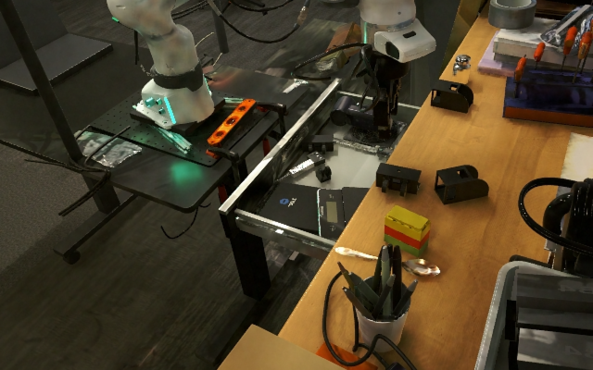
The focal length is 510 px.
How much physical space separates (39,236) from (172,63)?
1.470 meters

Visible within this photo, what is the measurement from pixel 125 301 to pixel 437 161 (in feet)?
4.770

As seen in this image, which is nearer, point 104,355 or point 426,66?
point 104,355

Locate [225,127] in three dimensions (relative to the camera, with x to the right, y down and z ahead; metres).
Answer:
(-0.187, -0.153, 1.338)

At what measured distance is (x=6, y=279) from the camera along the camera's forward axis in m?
2.112

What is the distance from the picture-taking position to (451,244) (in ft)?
2.710

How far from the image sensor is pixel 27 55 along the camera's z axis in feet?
3.729

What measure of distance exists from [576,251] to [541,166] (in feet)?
1.354

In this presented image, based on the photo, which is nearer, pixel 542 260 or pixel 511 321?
pixel 511 321

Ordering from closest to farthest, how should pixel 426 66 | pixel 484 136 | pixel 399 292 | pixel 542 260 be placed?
1. pixel 399 292
2. pixel 542 260
3. pixel 484 136
4. pixel 426 66

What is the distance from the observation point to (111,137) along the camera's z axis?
4.562 ft

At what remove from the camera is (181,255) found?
6.974 feet

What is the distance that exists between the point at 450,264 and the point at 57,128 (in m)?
0.998

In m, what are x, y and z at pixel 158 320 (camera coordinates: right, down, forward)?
(-0.515, 0.508, 1.892)

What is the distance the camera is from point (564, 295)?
55.0 centimetres

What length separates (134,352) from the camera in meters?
1.798

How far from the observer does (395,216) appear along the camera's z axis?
2.614ft
